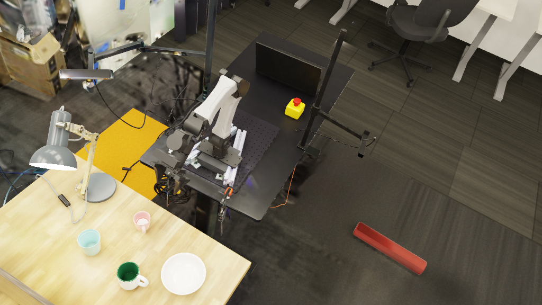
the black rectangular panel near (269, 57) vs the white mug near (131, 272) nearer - the white mug
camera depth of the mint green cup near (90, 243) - 5.0 feet
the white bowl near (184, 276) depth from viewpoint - 5.0 feet
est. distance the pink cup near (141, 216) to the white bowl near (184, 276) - 1.0 feet
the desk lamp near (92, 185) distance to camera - 5.5 feet
